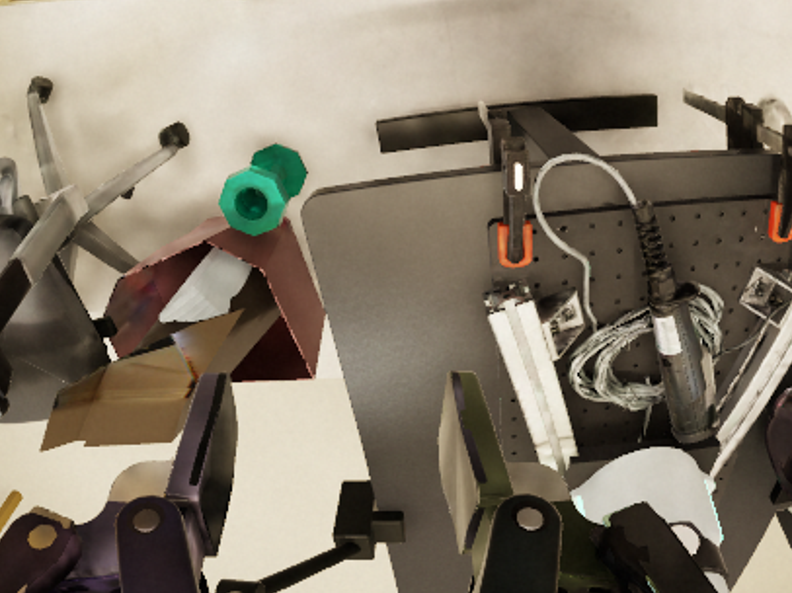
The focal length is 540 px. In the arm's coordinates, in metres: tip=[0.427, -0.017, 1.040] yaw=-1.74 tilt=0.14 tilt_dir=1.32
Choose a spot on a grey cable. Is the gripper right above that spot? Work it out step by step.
Grey cable: at (601, 377)
Where the gripper would land: (408, 61)
Offset right in the picture: about 0.207 m
Offset up in the picture: about -0.203 m
Picture right, in the arm's axes = (cos(yaw), sin(yaw)) = (cos(-1.74), sin(-1.74)) = (-0.168, -0.986)
Picture up, in the arm's axes = (-sin(yaw), cos(yaw)) = (0.986, -0.168)
Move = offset right * picture right + offset up * picture up = 0.207 * (-0.168, -0.986) + (-0.203) * (0.986, -0.168) = (-0.235, -0.170) m
Target = tip + move = (0.427, -0.017) + (-0.235, -0.170) = (0.192, -0.187) m
Length of the move = sqrt((-0.235)^2 + (-0.170)^2) = 0.290 m
Lined up (within 0.02 m)? 0.290 >= 0.02, so no
